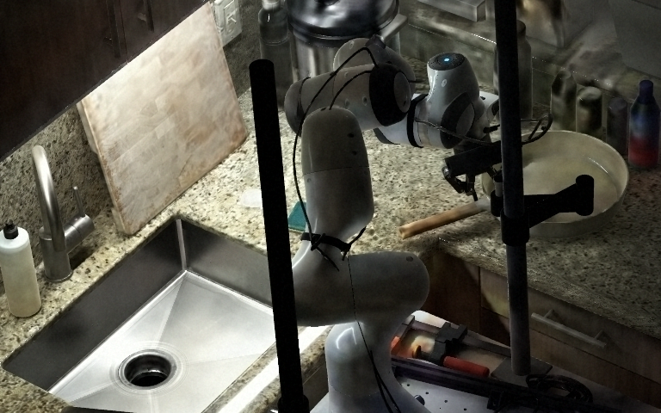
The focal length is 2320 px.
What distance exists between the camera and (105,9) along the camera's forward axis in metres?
3.840

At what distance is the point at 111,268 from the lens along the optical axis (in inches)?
174.62

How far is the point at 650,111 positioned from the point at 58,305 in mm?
1194

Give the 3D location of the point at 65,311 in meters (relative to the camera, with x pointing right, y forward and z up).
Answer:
(-0.498, 4.358, -0.197)

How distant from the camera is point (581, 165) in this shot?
180.38 inches

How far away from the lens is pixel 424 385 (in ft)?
13.600

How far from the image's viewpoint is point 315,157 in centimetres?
377.6

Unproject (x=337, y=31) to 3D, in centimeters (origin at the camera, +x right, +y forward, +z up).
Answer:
(1.5, 464.0, 35.1)

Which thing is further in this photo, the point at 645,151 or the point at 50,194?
the point at 645,151

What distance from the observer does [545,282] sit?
4339mm

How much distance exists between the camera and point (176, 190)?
4.569 meters

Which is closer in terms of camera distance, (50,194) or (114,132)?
(50,194)

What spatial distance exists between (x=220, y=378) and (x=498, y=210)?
0.707 m

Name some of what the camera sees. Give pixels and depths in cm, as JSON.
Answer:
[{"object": "clamp", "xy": [454, 335], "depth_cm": 422.6}, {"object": "water bottle", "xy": [640, 124], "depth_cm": 449.5}, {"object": "soap bottle", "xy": [13, 259], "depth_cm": 424.1}, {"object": "faucet spout", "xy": [41, 159], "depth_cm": 412.3}]

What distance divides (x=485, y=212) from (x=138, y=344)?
72.1 cm

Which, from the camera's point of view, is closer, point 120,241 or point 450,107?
point 450,107

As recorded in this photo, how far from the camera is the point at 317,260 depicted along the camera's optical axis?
3.757 meters

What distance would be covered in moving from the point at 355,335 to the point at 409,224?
0.600 meters
